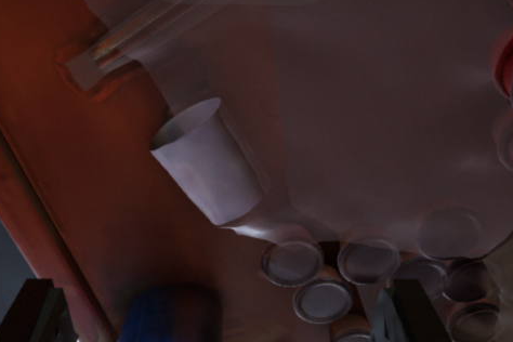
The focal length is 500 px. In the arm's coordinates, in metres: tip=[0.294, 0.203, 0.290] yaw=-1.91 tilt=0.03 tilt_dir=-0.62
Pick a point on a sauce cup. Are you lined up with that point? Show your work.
Sauce cup: pixel (321, 302)
Spot straight below the gripper: (221, 34)
Gap right in the picture ≈ 0.068 m
Gap up in the picture ≈ -0.178 m
Picture right, in the arm's axes = (cos(yaw), sin(yaw)) = (cos(-1.91), sin(-1.91)) = (-0.333, -0.943)
Picture up, in the arm's axes = (-sin(yaw), cos(yaw)) = (0.943, -0.333)
Move = gap right × picture right + gap up × picture up = 0.068 × (-0.333, -0.943) + (-0.178) × (0.943, -0.333) = (-0.190, -0.005) m
Goal = tip + move = (0.294, 0.203) + (-0.190, -0.005) = (0.104, 0.198) m
Distance to move = √((-0.190)² + (-0.005)²) = 0.190 m
Lined up (within 0.02 m)? 0.190 ≥ 0.02, so no
